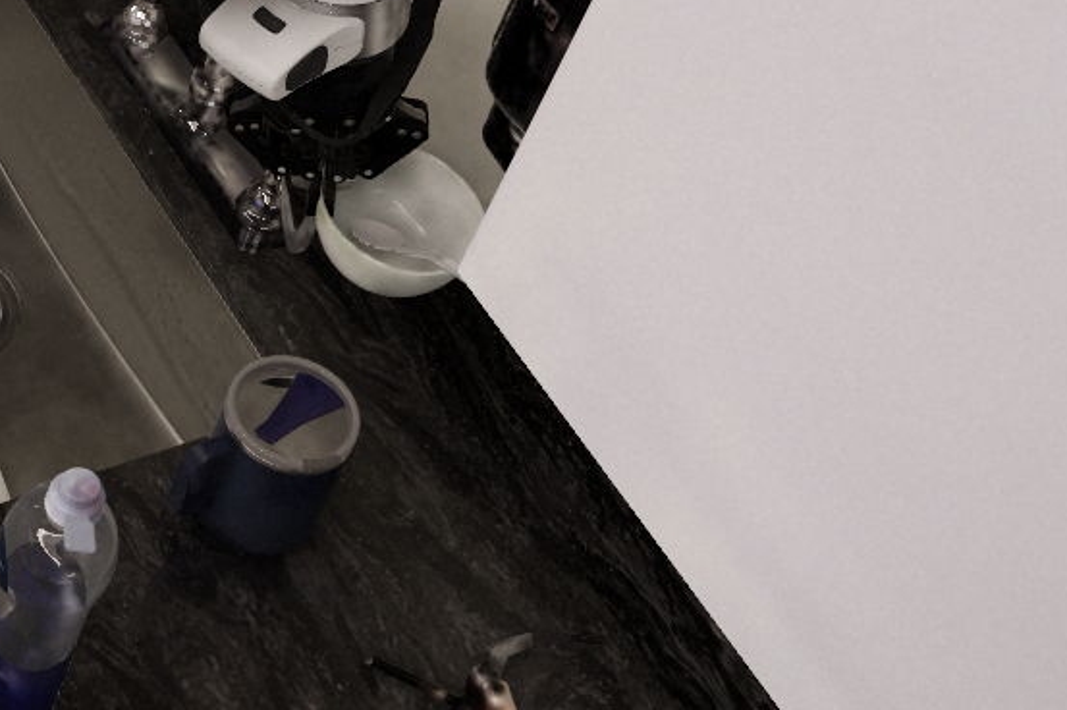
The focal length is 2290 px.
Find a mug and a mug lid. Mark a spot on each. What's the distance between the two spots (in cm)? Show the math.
Mug: pixel (244, 489), depth: about 147.0 cm
Mug lid: pixel (292, 413), depth: about 147.8 cm
Offset in the image plane: about 5.6 cm
Depth offset = 147.8 - 147.0 = 0.8 cm
Straight-line distance = sqrt(offset in the image plane^2 + depth offset^2) = sqrt(5.6^2 + 0.8^2) = 5.7 cm
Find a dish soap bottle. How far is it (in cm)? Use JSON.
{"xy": [35, 604], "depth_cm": 119.0}
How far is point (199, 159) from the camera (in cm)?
173.6
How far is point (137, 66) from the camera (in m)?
1.787
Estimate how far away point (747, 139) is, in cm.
91.5
